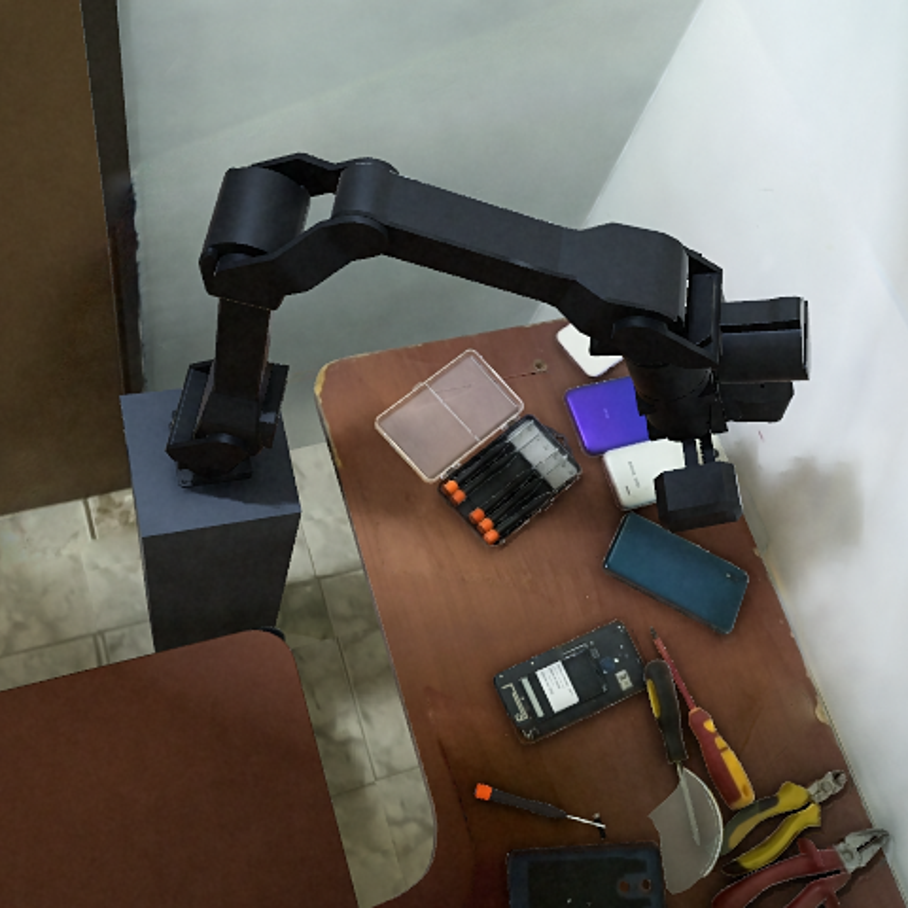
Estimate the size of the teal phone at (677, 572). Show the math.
True size ≈ 14.3 cm
Edge pixels: (613, 539), (739, 605)
Size in pixels = √((739 − 613)² + (605 − 539)²) = 142 px
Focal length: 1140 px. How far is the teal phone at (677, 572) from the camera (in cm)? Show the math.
Depth = focal length × true size / size in pixels = 1140 × 14.3 / 142 = 114.8 cm
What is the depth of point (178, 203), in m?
1.11
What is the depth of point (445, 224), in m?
0.69
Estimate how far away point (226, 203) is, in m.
0.71
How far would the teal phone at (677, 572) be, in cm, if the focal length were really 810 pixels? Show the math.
Depth = focal length × true size / size in pixels = 810 × 14.3 / 142 = 81.6 cm
